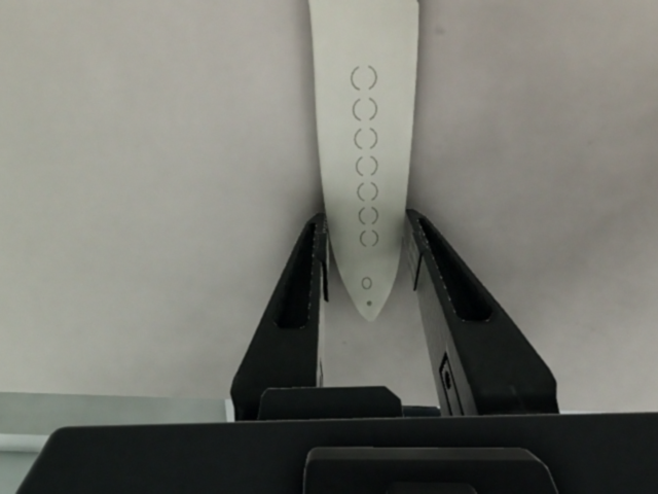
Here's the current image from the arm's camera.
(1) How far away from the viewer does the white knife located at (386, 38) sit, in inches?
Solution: 3.6
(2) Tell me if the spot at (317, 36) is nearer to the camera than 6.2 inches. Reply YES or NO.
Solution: YES.
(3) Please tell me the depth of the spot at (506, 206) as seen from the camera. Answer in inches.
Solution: 4.6
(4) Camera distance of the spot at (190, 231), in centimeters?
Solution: 12.4
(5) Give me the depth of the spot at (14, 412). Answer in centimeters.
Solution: 26.7
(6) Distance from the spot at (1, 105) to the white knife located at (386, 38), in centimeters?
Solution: 12.1
